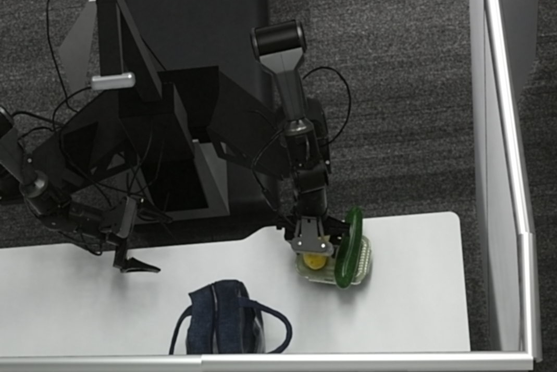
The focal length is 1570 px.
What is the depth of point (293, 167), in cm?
288.8
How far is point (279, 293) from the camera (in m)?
3.16
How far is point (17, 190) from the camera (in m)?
3.23
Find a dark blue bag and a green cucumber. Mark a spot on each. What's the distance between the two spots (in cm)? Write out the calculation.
Dark blue bag: at (217, 330), depth ≈ 295.1 cm
Green cucumber: at (342, 274), depth ≈ 304.6 cm
Gap across the image ≈ 25.8 cm
Depth gap = 304.6 - 295.1 = 9.5 cm
Straight-line distance = sqrt(gap across the image^2 + depth gap^2) = sqrt(25.8^2 + 9.5^2) = 27.5 cm
